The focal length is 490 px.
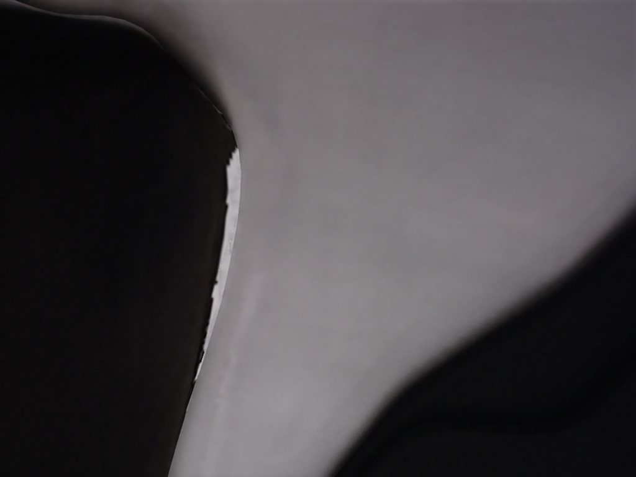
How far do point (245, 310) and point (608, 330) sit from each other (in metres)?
0.091

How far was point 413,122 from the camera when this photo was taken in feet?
0.385

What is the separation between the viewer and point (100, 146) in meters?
0.105

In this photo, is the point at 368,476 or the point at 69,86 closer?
the point at 69,86

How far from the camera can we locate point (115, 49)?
0.351 ft

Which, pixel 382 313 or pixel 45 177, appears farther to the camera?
pixel 382 313

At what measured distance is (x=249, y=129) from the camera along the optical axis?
4.74 inches

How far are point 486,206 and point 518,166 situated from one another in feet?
0.039

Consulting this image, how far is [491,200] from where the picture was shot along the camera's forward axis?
11.9 cm

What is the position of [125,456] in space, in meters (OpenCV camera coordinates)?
(-0.047, 0.053, 0.119)

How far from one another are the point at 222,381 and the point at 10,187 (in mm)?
70

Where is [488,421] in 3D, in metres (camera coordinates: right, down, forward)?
(0.044, 0.047, 0.126)

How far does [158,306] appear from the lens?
0.117 meters

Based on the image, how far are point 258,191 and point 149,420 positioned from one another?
63mm

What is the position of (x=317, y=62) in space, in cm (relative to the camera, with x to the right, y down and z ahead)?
(0.0, -4.2, 11.6)

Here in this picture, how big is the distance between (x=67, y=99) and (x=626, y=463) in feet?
0.509

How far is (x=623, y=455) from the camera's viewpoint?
0.120 m

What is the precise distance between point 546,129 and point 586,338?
0.052 m

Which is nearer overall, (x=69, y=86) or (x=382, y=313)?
(x=69, y=86)

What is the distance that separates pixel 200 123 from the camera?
11.5 centimetres

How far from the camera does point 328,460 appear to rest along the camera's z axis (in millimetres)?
136
